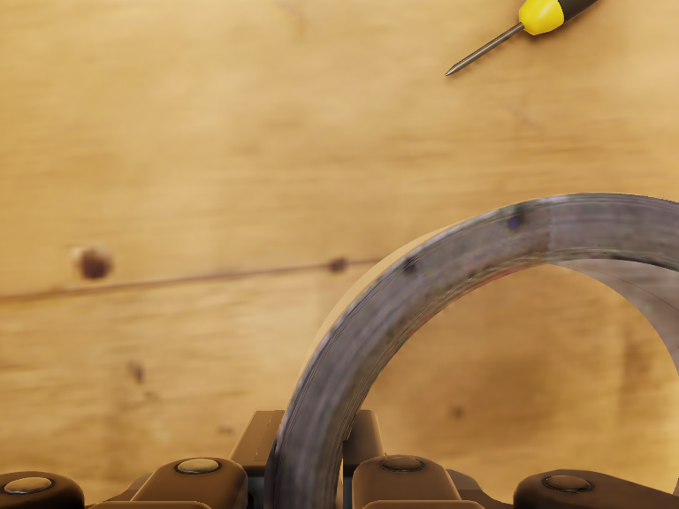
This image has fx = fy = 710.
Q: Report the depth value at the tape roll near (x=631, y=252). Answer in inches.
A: 4.2 inches
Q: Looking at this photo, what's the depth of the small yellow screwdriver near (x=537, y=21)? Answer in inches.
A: 7.4 inches
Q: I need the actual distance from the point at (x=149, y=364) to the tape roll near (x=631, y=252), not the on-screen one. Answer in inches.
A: 5.5 inches
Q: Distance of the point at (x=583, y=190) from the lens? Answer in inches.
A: 7.9 inches
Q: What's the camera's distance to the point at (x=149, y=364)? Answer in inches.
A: 8.0 inches
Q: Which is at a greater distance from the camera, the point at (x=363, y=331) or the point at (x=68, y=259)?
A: The point at (x=68, y=259)
